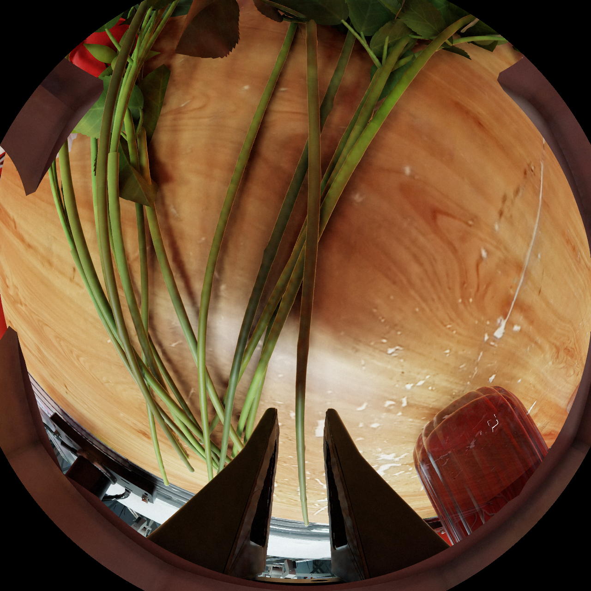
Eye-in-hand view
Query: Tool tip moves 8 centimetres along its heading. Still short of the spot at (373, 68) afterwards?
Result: Nope.
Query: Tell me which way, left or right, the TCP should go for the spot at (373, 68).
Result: Right.
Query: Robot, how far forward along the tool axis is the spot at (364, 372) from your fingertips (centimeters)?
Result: 3.1 centimetres.
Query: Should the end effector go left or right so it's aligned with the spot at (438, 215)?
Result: Right.
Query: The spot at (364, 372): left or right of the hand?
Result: Right.
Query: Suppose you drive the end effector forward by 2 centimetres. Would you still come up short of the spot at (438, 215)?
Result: Yep.
